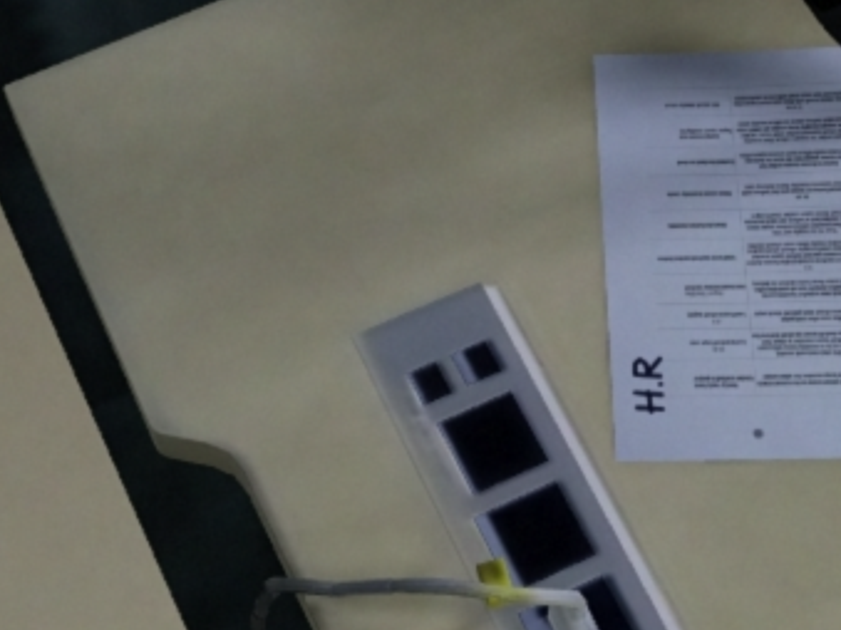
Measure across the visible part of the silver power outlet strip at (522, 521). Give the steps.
Real size ≈ 6.4 cm
Endpoints: (456, 554), (590, 488)
Size in the image = √((590 − 456)² + (554 − 488)²) = 149 px
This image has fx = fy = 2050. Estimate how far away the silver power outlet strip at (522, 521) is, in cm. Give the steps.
Depth = focal length × real size ÷ size in the image = 2050 × 6.4 ÷ 149 = 88.1 cm
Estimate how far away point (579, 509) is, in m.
0.872
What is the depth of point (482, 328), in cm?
91.2
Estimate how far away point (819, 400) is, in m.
0.891
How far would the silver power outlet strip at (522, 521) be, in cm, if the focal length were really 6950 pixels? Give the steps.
Depth = focal length × real size ÷ size in the image = 6950 × 6.4 ÷ 149 = 298.5 cm
